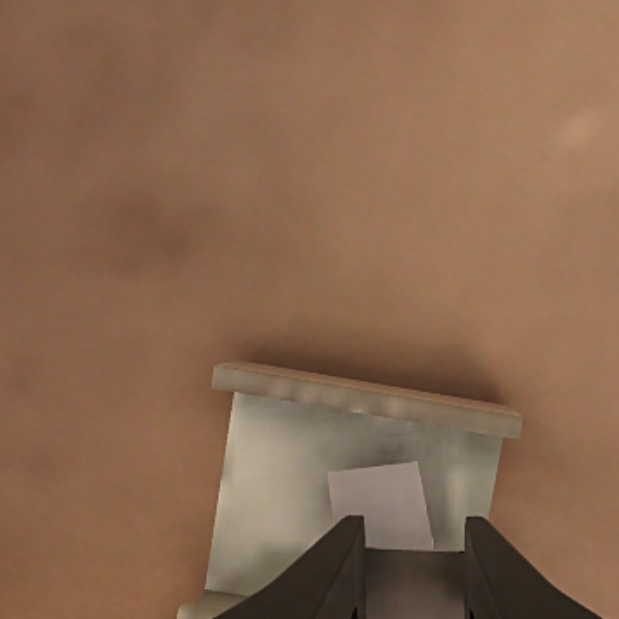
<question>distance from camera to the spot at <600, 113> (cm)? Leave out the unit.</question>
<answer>14.7</answer>
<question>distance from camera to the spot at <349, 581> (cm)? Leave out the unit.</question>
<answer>9.1</answer>
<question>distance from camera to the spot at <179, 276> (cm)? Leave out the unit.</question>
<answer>15.8</answer>
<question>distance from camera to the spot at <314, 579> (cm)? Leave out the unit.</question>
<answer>8.1</answer>
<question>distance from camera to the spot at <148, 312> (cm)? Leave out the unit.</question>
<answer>15.9</answer>
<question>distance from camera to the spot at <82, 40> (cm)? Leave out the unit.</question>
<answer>16.1</answer>
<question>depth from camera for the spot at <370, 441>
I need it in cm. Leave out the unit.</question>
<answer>15.1</answer>
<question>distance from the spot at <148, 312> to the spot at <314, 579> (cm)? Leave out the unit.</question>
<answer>8.9</answer>
